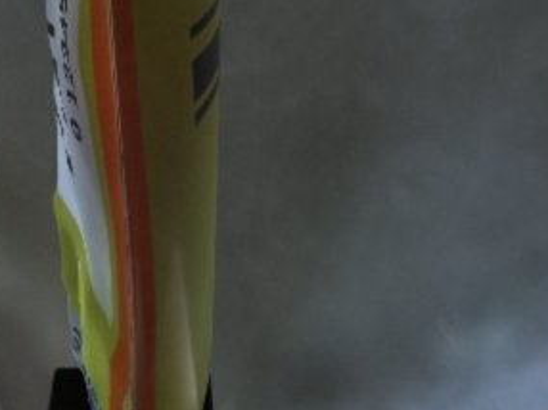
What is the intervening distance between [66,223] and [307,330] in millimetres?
163

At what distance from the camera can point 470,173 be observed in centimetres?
27.5

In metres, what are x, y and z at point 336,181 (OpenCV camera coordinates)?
(0.018, -0.007, 0.301)

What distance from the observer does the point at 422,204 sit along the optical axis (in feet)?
0.92

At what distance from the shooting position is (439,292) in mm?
268

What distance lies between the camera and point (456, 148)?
0.28 m

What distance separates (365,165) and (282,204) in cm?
2.8

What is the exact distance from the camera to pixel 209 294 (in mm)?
120

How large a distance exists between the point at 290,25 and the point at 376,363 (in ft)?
0.41

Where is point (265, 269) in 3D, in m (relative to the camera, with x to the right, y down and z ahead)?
(-0.003, 0.019, 0.296)

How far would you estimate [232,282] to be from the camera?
29.5 cm

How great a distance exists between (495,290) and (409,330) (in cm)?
2.5

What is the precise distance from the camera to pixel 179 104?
0.10 meters

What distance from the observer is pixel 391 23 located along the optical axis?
0.31 meters

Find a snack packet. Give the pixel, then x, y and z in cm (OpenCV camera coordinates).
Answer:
[131, 73], at (-1.2, -1.1, 8.4)
